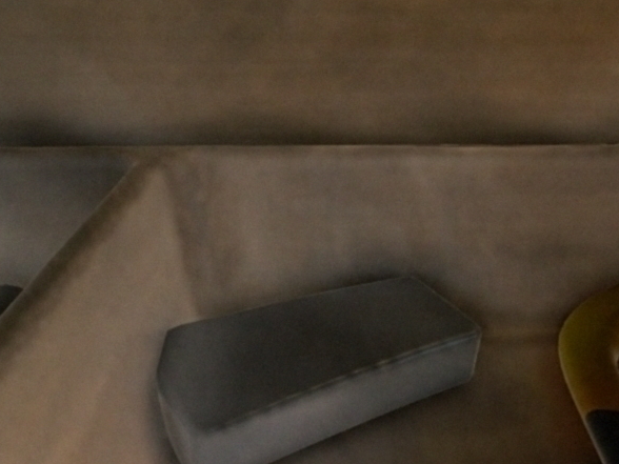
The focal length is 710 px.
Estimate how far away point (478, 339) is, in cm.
14.7
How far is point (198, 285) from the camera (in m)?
0.159
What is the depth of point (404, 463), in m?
0.130
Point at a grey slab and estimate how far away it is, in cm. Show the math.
Pixel: (335, 359)
Edge pixels: (164, 419), (447, 301)
Apparent size = √((447 − 164)² + (419 − 301)²) = 307 px
Real size ≈ 6.3 cm
Distance = focal length × real size ÷ apparent size = 710 × 6.3 ÷ 307 = 14.6 cm
